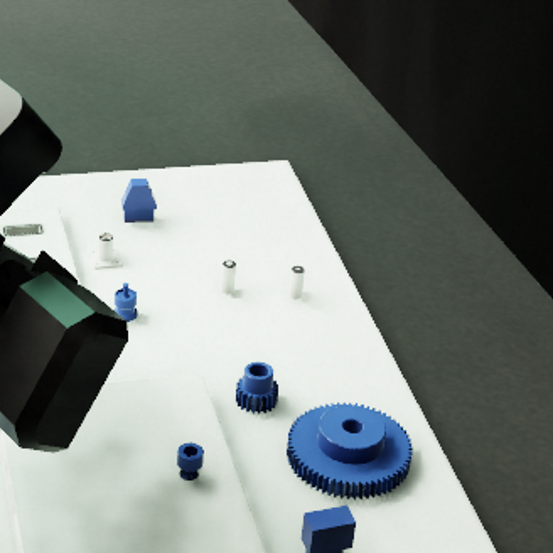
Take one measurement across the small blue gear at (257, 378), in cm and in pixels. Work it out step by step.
Real span ≈ 2.6 cm
Edge pixels: (257, 360), (257, 410)
Span in the image = 410 - 360 = 50 px
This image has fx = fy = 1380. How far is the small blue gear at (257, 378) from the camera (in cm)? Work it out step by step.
Depth = focal length * real span / span in the image = 1380 * 2.6 / 50 = 71.8 cm
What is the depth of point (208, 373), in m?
0.739
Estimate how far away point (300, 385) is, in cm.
73.7
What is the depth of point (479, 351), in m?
0.785
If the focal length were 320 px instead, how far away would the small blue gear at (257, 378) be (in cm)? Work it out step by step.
Depth = focal length * real span / span in the image = 320 * 2.6 / 50 = 16.6 cm
